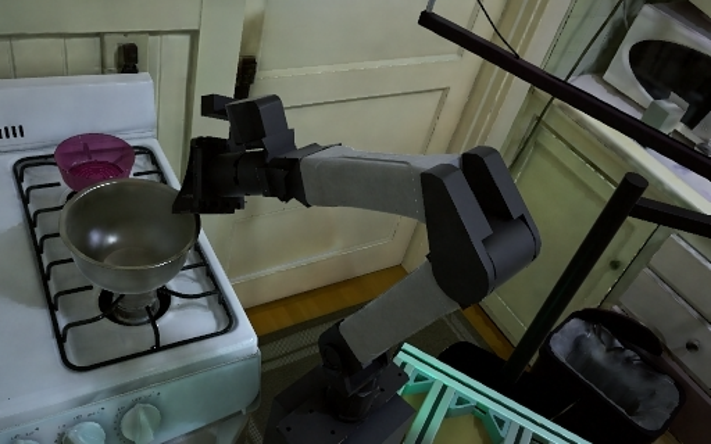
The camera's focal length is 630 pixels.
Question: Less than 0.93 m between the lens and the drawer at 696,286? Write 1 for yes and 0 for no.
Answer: 0

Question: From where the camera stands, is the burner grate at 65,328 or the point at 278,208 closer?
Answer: burner grate at 65,328

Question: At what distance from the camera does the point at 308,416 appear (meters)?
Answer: 0.82

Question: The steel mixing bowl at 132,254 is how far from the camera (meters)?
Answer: 0.91

